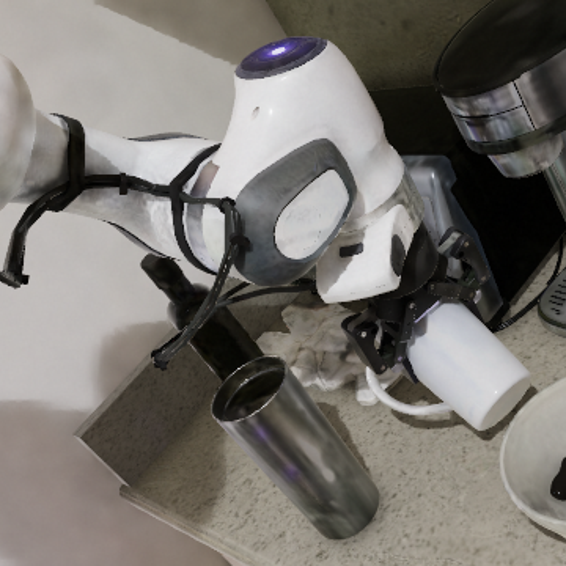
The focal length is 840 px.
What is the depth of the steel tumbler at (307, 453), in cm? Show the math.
Physical span ≈ 19.7 cm
Opposite edges: (233, 372), (370, 521)
Span in pixels = √((370 − 233)² + (521 − 372)²) = 202 px
Depth = focal length × physical span ÷ span in pixels = 840 × 19.7 ÷ 202 = 81.9 cm
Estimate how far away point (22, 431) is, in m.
0.98
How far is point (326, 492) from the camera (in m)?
0.78
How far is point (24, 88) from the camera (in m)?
0.44
